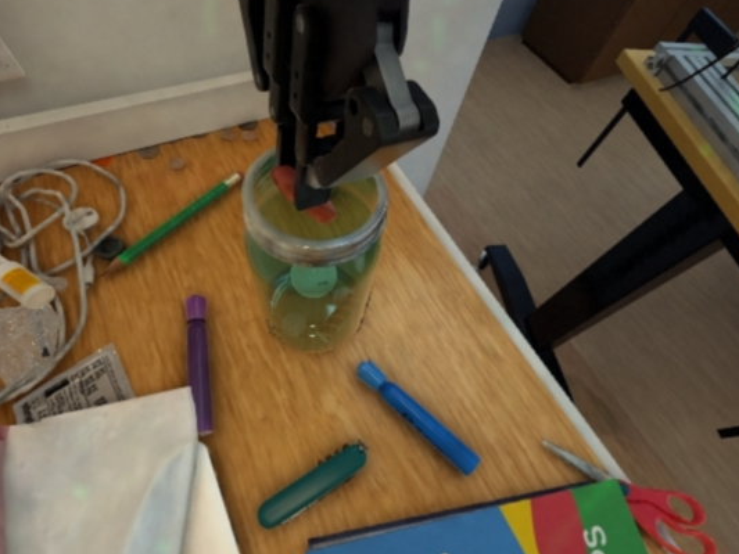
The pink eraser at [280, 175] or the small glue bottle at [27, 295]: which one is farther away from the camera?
The small glue bottle is farther.

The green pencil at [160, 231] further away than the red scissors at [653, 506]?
Yes.

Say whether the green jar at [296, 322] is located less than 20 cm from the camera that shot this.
No.

